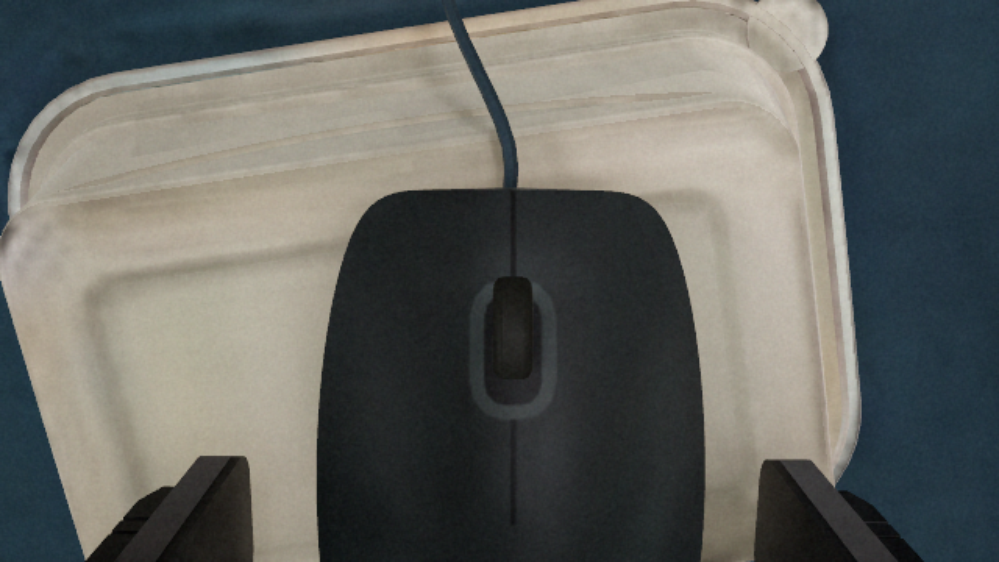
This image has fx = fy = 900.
pixel (50, 113) lateral position vs fingertips	Left by 10.0 cm.
fingertip approach distance the mouse cable at (509, 142)	0.7 cm.
tool tip to pixel (776, 434)	5.2 cm.
pixel (615, 49) sideways correction	Right by 2.4 cm.
distance camera to pixel (615, 49)	19.1 cm.
in-hand camera vertical offset from the tool axis to the mouse cable at (509, 142)	Up by 5.9 cm.
Camera frame vertical offset sign from the gripper's centerline for pixel (615, 49)	Up.
